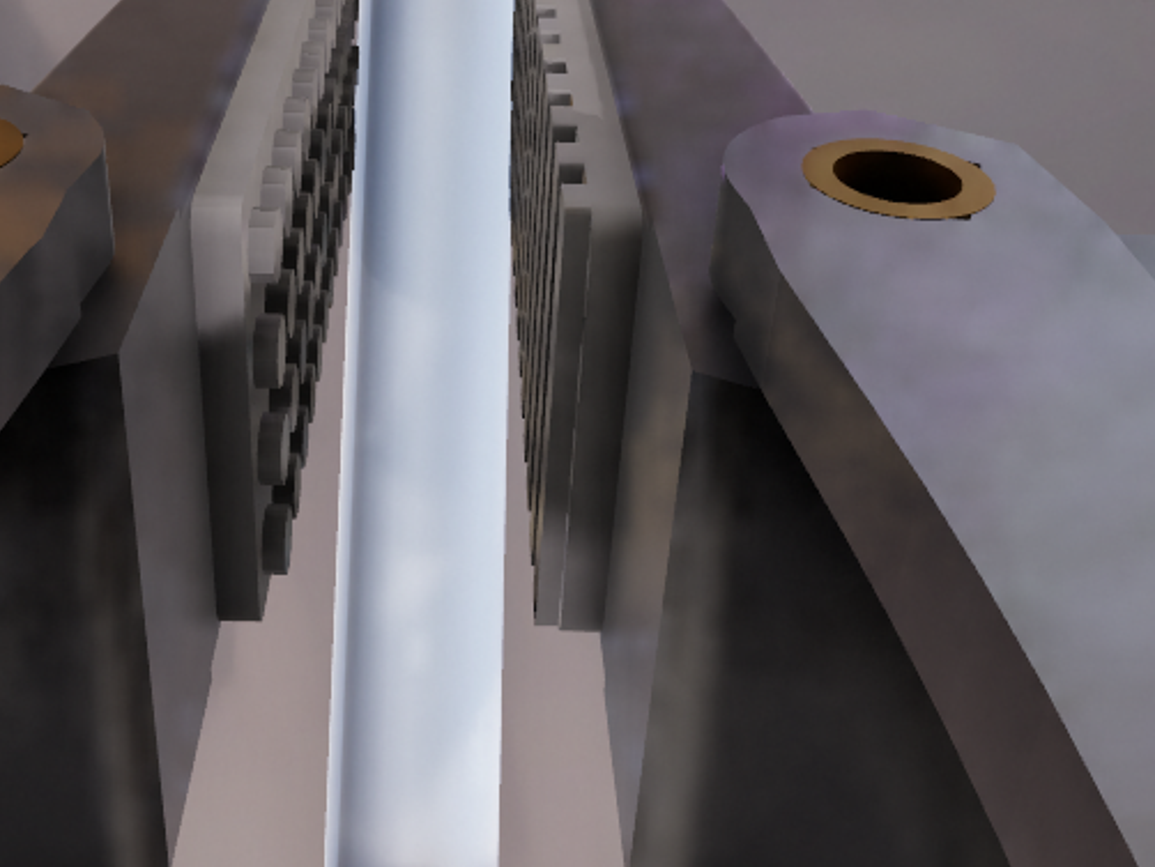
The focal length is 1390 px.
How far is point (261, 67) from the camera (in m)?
0.067
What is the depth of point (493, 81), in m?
0.103
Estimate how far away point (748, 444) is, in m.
0.043
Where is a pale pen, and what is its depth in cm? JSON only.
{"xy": [449, 208], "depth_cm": 10.0}
